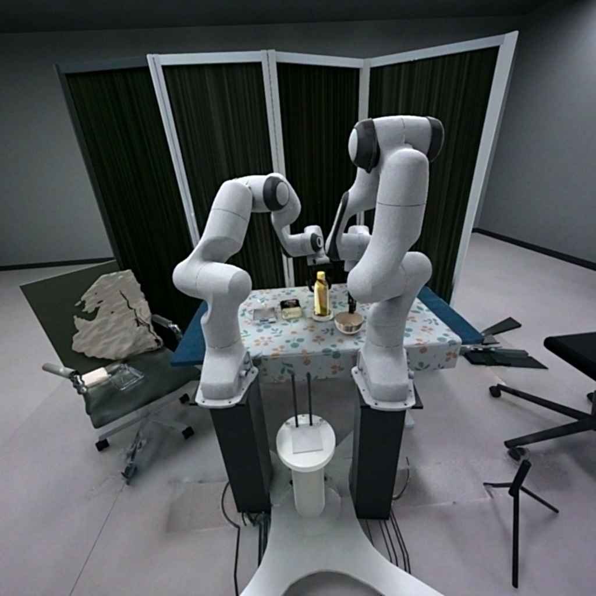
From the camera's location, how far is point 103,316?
1473mm

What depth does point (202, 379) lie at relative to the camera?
2.672ft

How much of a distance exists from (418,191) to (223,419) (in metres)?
0.898

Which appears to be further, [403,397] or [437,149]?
[403,397]

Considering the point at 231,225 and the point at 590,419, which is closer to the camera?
the point at 231,225

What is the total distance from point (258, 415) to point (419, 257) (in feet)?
2.536

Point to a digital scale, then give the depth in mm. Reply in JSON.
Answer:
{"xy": [259, 314], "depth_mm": 1262}

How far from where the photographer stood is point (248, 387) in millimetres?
858

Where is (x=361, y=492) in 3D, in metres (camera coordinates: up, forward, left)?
(-0.755, 1.069, -0.245)

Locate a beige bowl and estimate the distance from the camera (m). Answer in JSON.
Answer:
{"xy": [346, 318], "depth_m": 1.161}

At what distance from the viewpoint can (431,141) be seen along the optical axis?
624mm

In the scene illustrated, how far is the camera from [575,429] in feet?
4.370

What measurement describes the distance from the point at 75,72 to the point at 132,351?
128.4 centimetres

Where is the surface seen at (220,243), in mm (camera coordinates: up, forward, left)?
(149, 756, 213)

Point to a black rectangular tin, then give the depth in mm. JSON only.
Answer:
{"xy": [290, 311], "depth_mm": 1223}

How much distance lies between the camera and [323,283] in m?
1.157

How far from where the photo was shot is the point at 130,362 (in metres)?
1.499

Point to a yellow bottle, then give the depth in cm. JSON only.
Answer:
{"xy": [322, 305], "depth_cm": 119.2}

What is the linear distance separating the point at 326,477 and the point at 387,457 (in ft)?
1.214

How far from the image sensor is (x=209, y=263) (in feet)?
2.498

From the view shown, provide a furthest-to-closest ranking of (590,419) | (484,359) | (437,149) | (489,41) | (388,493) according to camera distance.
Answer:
1. (484,359)
2. (590,419)
3. (489,41)
4. (388,493)
5. (437,149)
